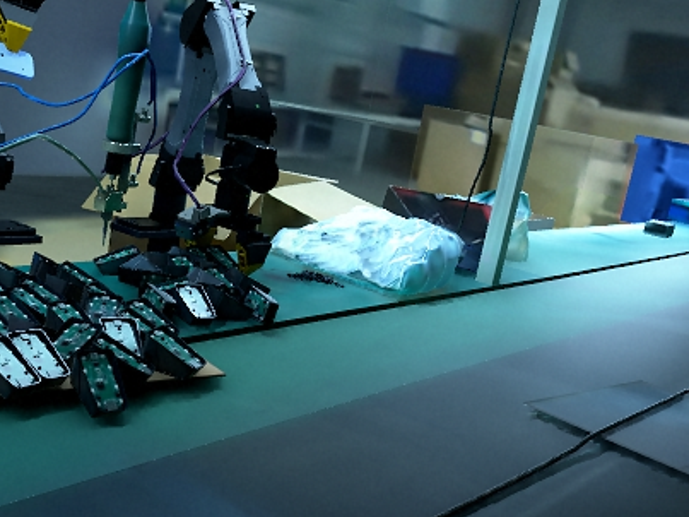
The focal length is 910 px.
| the spot at (202, 368) camera depth | 102.5cm |
| the spot at (399, 255) camera depth | 162.9cm |
| the spot at (472, 502) camera depth | 82.8cm |
| the spot at (2, 300) camera depth | 101.7cm |
